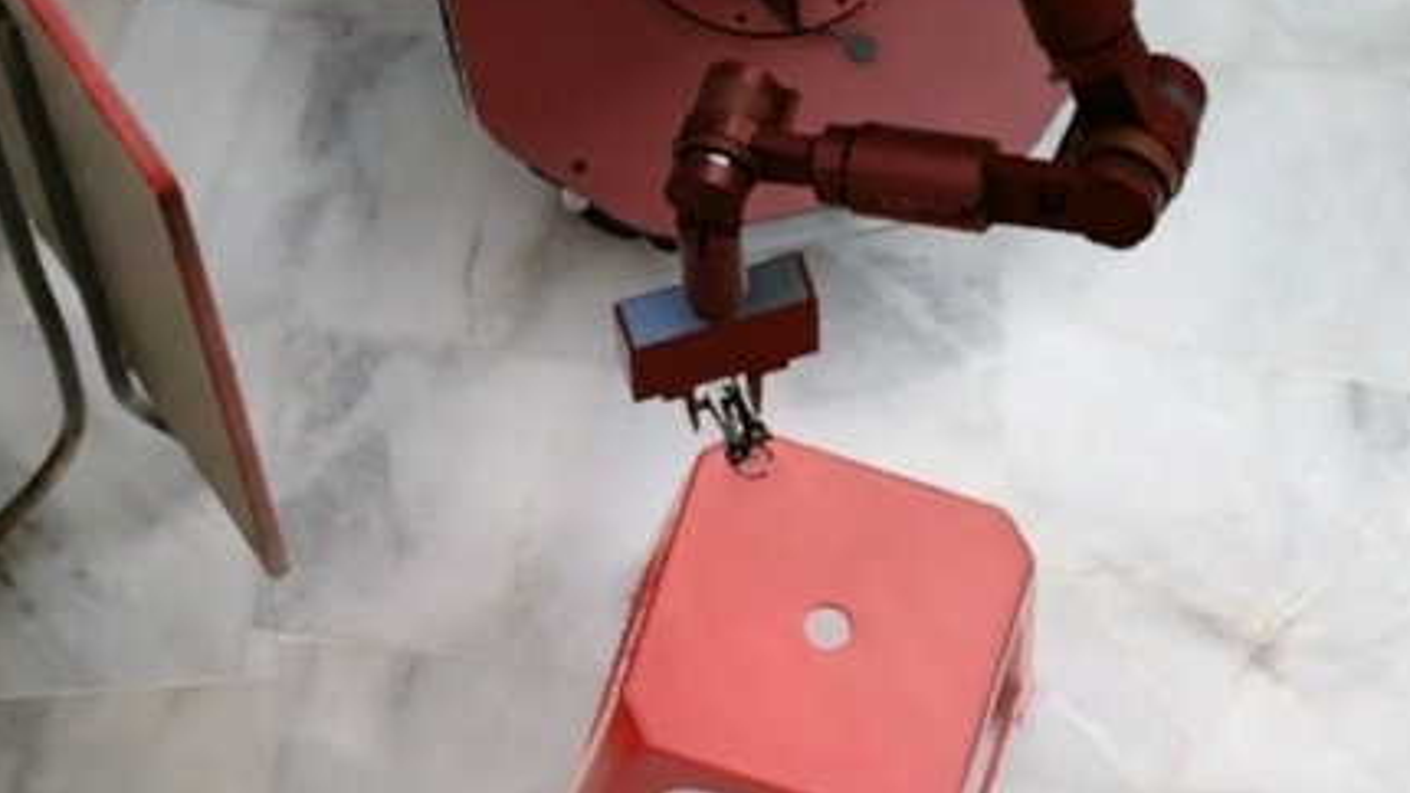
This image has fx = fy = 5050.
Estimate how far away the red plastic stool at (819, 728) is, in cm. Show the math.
Actual span ~ 33.4 cm
Edge pixels: (610, 662), (993, 783)
Span in pixels = sqrt((993 - 610)**2 + (783 - 662)**2) = 402 px
Distance from the camera = focal length * actual span / span in pixels = 5050 * 33.4 / 402 = 419.6 cm
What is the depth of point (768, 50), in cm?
425.9
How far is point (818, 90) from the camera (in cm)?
425.4
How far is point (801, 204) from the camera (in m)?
4.223
